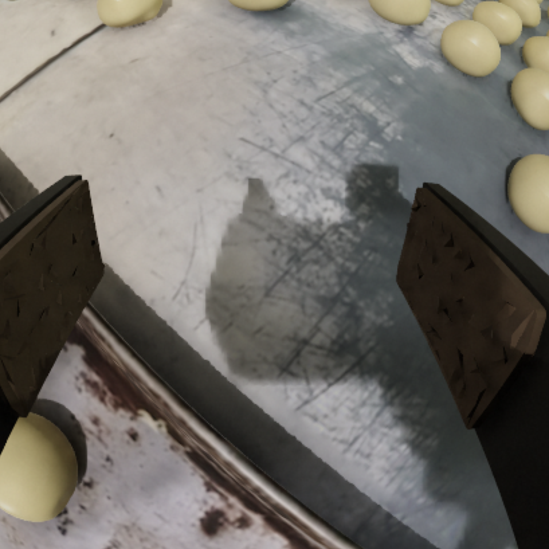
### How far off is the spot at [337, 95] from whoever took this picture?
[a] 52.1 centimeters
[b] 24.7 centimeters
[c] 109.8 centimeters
b

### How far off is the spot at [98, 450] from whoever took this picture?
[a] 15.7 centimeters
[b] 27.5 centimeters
a

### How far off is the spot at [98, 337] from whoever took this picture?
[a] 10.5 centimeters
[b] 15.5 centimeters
b

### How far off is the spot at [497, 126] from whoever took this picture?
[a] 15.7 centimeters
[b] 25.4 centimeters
b

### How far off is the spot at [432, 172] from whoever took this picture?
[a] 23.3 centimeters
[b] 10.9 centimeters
a

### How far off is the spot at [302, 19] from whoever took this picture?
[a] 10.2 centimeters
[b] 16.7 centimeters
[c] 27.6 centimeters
c

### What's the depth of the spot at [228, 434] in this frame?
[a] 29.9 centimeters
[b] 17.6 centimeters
b

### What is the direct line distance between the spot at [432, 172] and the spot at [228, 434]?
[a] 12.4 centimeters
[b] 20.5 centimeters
b

